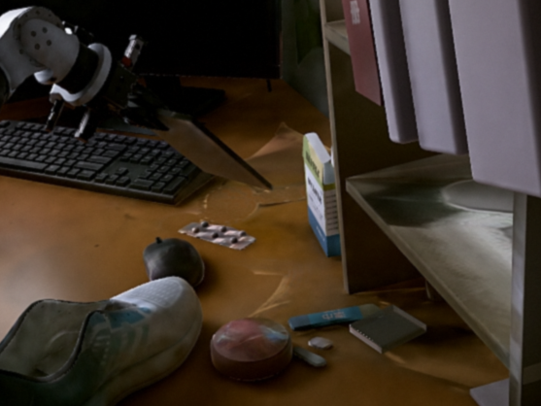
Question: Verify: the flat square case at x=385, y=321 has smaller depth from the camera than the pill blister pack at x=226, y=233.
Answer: Yes.

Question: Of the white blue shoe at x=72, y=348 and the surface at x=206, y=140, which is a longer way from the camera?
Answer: The surface at x=206, y=140.

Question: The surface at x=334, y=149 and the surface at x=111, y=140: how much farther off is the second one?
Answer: 45.5 cm.

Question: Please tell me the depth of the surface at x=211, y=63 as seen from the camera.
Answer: 127.5 cm.

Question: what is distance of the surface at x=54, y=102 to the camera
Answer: 93.4 cm.

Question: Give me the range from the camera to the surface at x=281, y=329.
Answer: 82.7 cm.

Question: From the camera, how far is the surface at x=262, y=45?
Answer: 123.5 cm.

